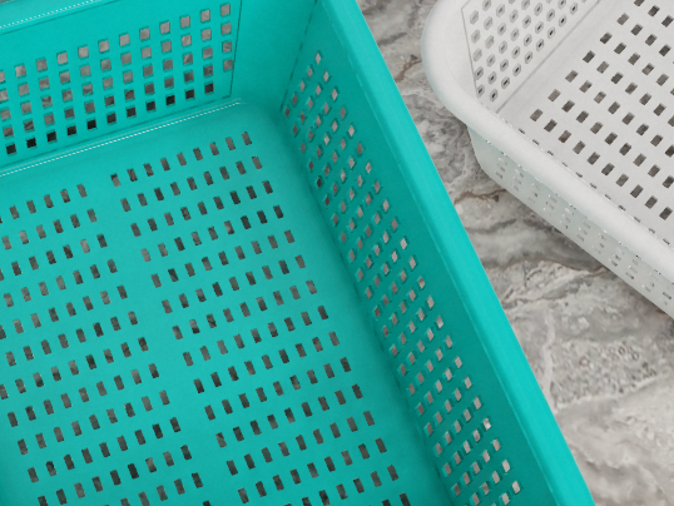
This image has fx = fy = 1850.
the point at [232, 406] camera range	91 cm
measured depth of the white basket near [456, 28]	90 cm
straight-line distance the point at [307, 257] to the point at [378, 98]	11 cm
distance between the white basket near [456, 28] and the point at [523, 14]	7 cm
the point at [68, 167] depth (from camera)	95 cm
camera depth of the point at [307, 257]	94 cm
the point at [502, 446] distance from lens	84 cm
